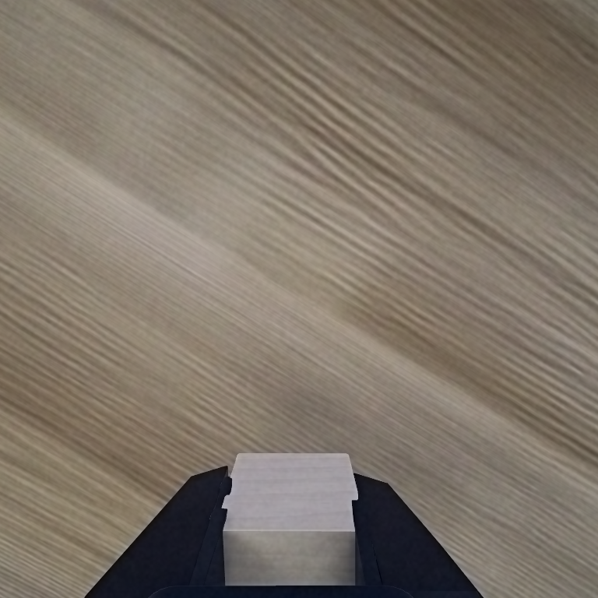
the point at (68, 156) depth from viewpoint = 16.4 cm
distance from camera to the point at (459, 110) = 16.0 cm
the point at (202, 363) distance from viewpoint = 17.6 cm
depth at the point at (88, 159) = 16.4 cm
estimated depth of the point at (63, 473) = 18.3 cm
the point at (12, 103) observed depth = 16.2 cm
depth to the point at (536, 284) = 16.9 cm
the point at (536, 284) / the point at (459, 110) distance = 8.6 cm
